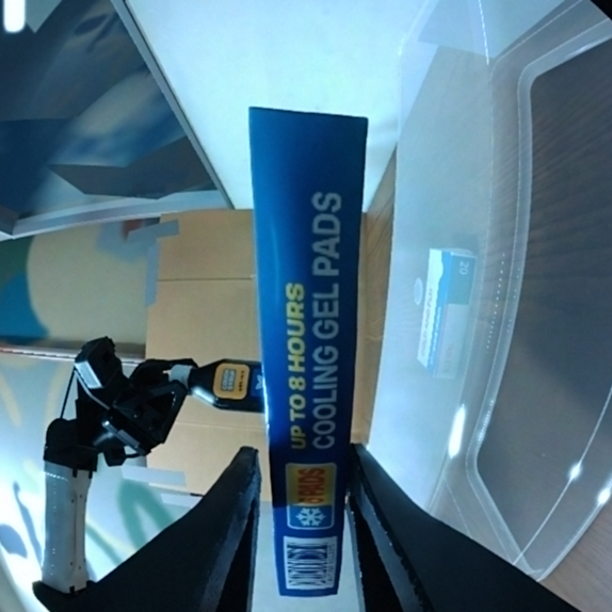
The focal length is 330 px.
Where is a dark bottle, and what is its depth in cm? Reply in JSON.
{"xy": [232, 388], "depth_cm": 28.9}
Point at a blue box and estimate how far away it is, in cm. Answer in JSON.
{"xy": [299, 316], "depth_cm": 6.5}
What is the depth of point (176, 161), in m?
0.62
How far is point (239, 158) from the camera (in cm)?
57.5
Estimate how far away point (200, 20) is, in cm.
23.3
